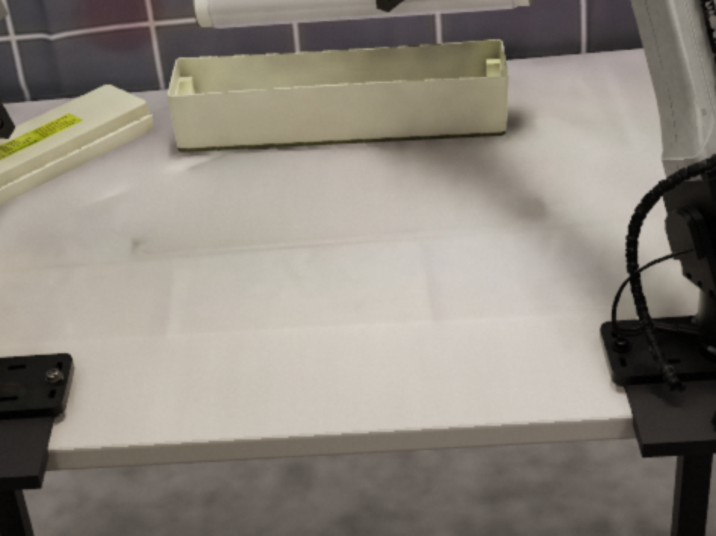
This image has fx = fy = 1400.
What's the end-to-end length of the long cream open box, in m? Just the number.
0.33

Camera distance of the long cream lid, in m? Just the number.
1.47

